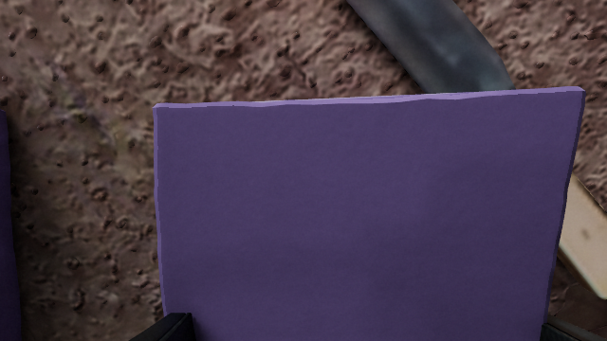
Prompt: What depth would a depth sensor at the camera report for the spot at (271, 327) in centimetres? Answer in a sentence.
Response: From the lens, the spot at (271, 327) is about 7.9 cm away.

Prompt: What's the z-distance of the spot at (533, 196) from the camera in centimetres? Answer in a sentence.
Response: From the viewpoint of this photo, the spot at (533, 196) is 7.0 cm away.

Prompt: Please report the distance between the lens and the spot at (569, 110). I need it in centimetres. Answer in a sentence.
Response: From where the picture was taken, the spot at (569, 110) is about 6.6 cm away.

